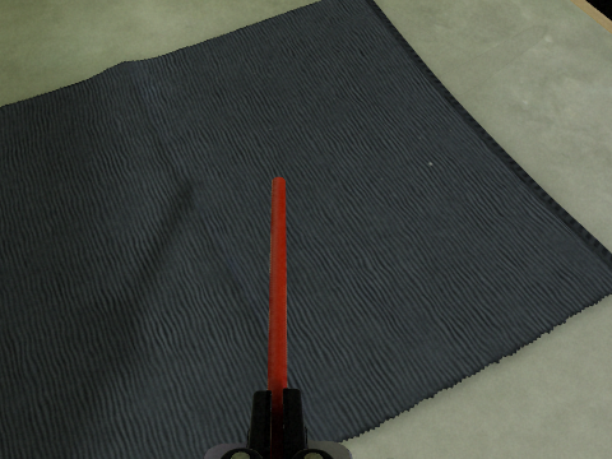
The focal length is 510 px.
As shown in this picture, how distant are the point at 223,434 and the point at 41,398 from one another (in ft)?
0.35

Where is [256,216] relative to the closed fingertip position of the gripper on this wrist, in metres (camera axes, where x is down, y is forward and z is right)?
(-0.073, 0.163, -0.023)

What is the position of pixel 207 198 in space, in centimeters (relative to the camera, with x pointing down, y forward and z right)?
(-2.1, 34.8, -6.8)

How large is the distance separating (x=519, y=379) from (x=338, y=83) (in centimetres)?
24.7

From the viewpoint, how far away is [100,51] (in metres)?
0.42

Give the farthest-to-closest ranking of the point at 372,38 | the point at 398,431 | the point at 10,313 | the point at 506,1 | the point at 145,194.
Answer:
the point at 506,1, the point at 372,38, the point at 145,194, the point at 10,313, the point at 398,431

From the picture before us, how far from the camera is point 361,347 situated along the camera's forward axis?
0.30 meters

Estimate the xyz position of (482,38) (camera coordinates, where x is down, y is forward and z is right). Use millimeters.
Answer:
(-160, 439, 148)

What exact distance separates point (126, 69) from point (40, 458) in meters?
0.29

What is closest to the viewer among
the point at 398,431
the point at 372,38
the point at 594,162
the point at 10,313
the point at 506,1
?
the point at 398,431

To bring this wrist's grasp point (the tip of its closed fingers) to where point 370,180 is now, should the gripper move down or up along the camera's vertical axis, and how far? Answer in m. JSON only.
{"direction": "up", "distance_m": 0.098}

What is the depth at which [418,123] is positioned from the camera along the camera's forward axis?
0.39 m

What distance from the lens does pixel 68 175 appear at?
355mm

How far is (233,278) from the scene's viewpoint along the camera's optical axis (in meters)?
0.32

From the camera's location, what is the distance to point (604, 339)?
0.31m

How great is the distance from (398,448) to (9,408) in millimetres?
215

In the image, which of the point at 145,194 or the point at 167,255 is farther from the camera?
the point at 145,194

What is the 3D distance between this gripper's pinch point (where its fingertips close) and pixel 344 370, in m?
0.12

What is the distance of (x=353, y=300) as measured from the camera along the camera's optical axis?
0.31 m

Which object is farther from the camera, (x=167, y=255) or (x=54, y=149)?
(x=54, y=149)

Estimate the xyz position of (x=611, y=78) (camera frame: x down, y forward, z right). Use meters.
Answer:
(-0.119, 0.417, 0.240)

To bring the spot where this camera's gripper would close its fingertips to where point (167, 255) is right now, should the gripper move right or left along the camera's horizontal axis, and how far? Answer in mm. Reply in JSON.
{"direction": "left", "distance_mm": 80}

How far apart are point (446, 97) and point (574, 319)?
0.606ft

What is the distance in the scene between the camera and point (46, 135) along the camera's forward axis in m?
0.37

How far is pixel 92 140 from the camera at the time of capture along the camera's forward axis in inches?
14.64

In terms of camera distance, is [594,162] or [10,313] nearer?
[10,313]

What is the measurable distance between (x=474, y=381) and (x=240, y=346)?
135 mm
